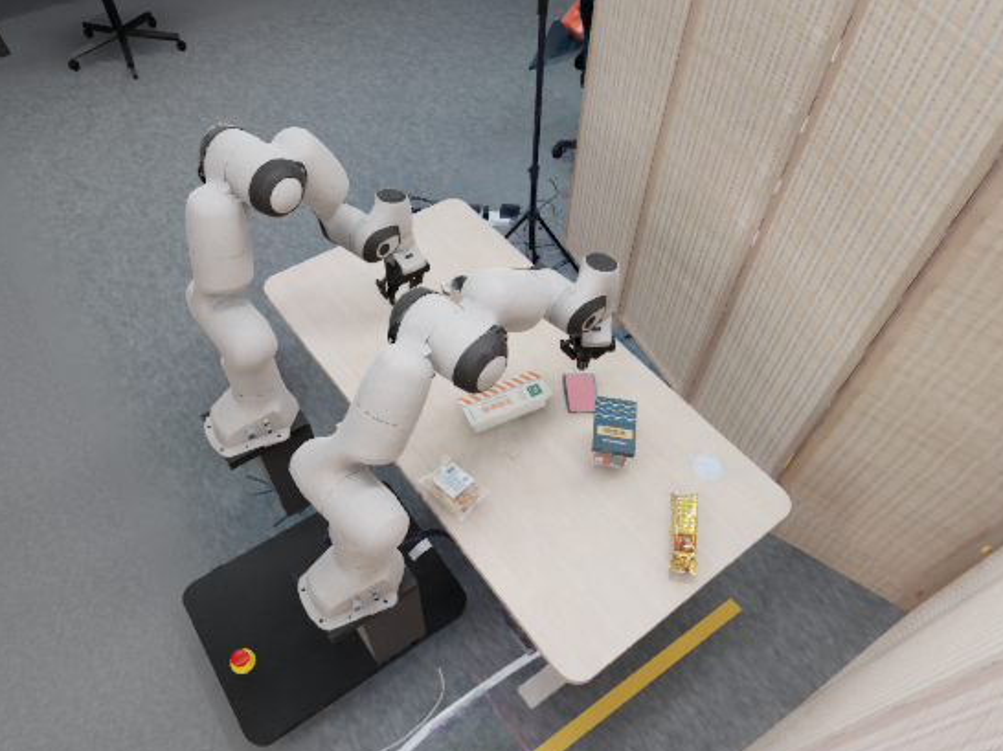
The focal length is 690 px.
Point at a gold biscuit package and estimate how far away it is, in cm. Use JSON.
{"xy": [680, 553], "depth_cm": 148.7}
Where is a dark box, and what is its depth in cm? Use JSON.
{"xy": [616, 436], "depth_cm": 156.6}
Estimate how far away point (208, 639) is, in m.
1.965
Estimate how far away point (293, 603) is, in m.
2.032
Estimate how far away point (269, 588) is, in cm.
205.6
